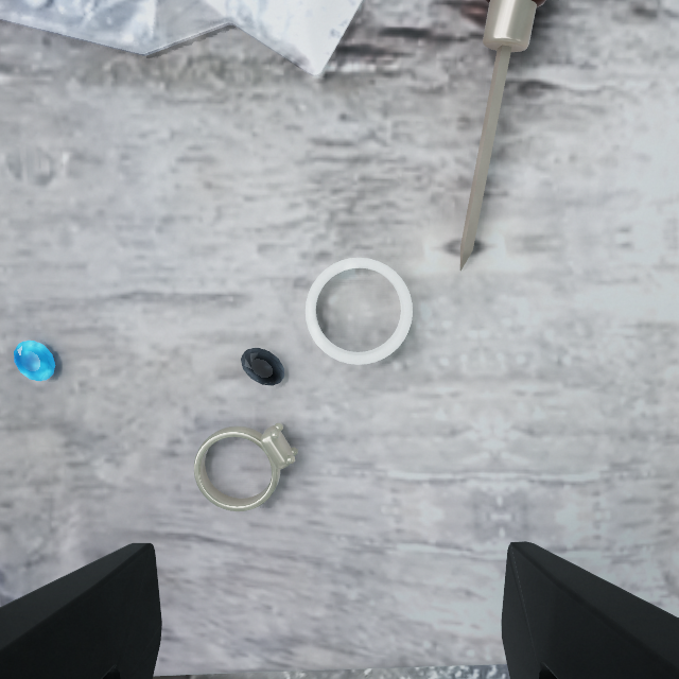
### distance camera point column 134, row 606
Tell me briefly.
The camera is separated from point column 134, row 606 by 7.1 centimeters.

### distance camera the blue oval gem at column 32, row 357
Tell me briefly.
The camera is separated from the blue oval gem at column 32, row 357 by 12.6 centimeters.

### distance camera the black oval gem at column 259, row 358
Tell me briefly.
The camera is separated from the black oval gem at column 259, row 358 by 12.6 centimeters.

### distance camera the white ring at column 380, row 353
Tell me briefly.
The camera is separated from the white ring at column 380, row 353 by 12.5 centimeters.

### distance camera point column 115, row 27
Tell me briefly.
The camera is separated from point column 115, row 27 by 11.8 centimeters.

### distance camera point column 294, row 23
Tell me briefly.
The camera is separated from point column 294, row 23 by 11.7 centimeters.

